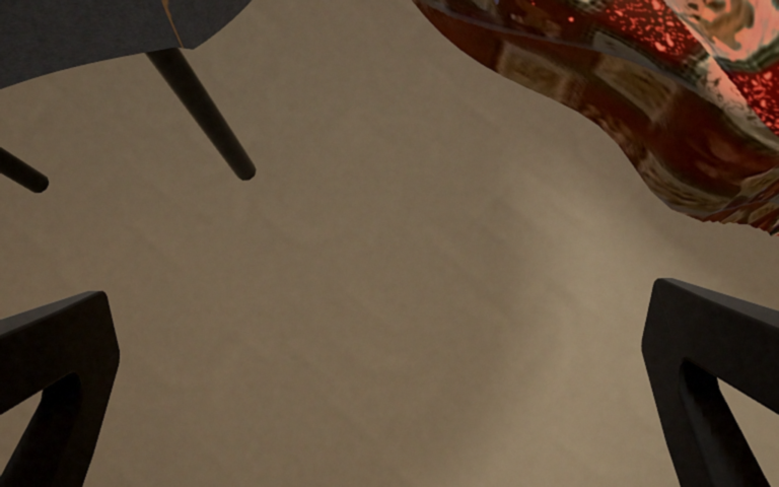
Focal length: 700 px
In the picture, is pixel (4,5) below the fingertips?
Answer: no
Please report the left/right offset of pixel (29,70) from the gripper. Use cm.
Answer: left: 14.1
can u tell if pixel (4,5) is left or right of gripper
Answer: left
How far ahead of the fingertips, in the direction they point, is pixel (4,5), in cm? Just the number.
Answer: 15.2
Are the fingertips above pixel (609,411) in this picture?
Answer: yes
